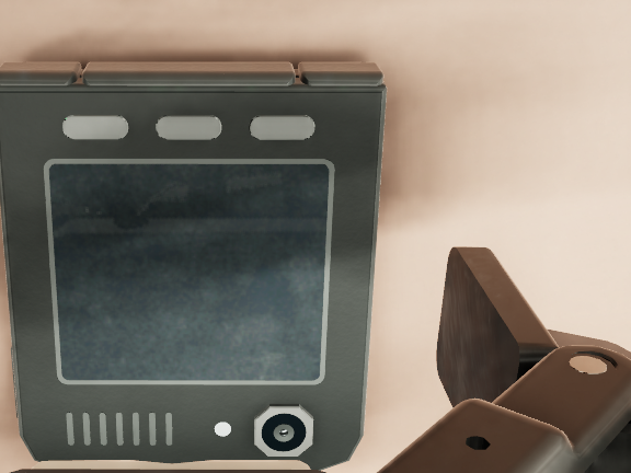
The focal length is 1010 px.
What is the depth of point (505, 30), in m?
0.19
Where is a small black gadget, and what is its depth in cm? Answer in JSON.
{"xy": [243, 212], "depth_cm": 19.0}
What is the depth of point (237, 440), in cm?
20.9
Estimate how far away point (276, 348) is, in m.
0.20
